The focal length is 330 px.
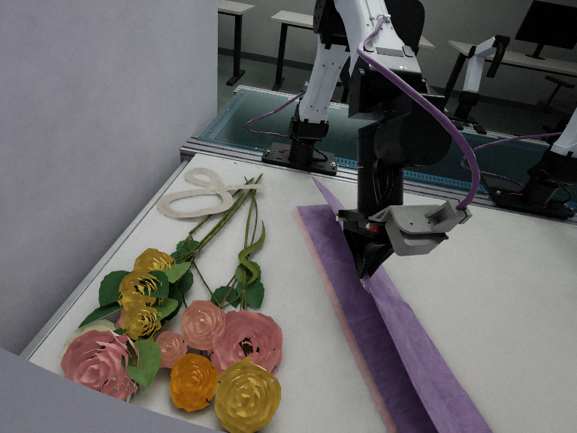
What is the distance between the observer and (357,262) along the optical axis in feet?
1.555

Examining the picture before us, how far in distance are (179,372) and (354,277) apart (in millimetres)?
323

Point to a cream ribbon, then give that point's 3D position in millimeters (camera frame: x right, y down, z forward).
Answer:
(220,187), at (-152, -64, 737)

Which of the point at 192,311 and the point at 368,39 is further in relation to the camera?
the point at 192,311

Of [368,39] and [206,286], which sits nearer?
[368,39]

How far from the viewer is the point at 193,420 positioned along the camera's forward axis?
0.375 m

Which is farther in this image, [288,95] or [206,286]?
[288,95]

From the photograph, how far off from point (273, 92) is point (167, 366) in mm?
1147

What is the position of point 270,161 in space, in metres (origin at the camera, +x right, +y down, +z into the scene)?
(-0.046, -0.143, 0.858)

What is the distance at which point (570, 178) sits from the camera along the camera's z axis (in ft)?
2.504

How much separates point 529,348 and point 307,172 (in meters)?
0.570

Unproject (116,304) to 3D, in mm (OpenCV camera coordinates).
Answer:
(-232, 119, 445)

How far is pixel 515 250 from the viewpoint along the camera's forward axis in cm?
71.4

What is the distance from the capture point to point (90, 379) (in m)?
0.363

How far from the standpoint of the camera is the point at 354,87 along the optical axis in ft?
1.335

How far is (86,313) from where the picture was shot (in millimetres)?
461

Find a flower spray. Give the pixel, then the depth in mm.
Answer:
(264, 349), 416 mm

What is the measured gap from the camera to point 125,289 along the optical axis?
0.451 meters

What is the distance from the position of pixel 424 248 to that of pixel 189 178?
57.1 cm
